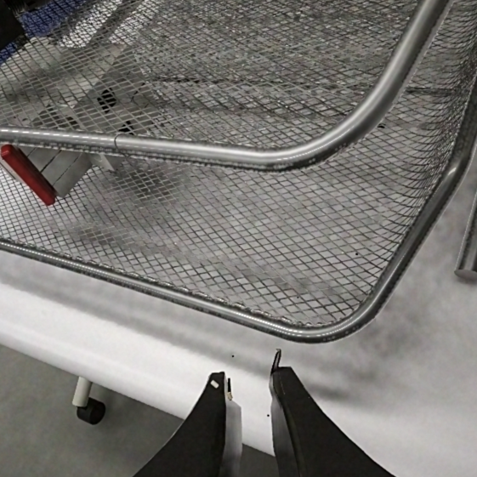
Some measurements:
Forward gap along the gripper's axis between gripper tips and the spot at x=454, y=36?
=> Around 7.3 inches to go.
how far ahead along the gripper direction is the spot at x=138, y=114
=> 4.6 inches along the approach axis.
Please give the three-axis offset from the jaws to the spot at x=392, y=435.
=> 2.1 inches right, 1.1 inches down and 0.8 inches forward from the fingertips.
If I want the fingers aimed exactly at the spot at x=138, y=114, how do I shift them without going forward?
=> 2.0 inches left and 2.9 inches up in the tool frame.
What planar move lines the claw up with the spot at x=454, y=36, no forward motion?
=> Adjust 4.6 inches right and 4.4 inches up.
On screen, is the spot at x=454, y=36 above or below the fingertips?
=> The spot at x=454, y=36 appears above the fingertips in the image.
